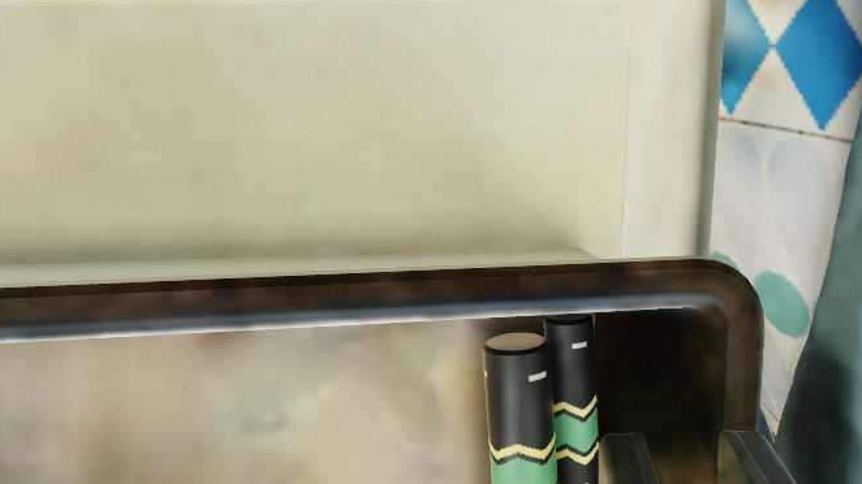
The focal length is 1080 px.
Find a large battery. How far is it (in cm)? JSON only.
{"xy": [514, 432], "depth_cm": 20.7}
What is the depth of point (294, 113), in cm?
22.6
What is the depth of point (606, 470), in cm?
15.2
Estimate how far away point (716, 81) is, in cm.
25.5
